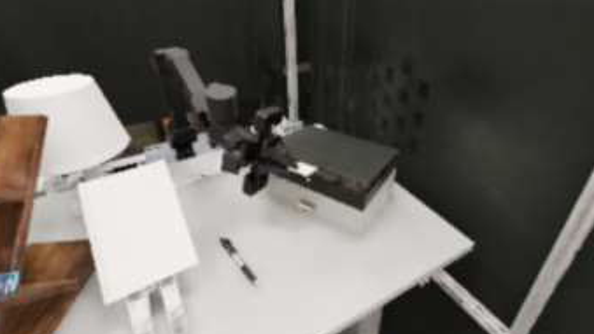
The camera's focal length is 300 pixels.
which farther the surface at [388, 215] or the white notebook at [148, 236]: surface at [388, 215]
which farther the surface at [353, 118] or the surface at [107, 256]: surface at [353, 118]
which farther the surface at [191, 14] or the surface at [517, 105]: surface at [191, 14]
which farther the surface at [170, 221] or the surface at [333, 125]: surface at [333, 125]
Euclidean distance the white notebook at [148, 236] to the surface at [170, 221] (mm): 39
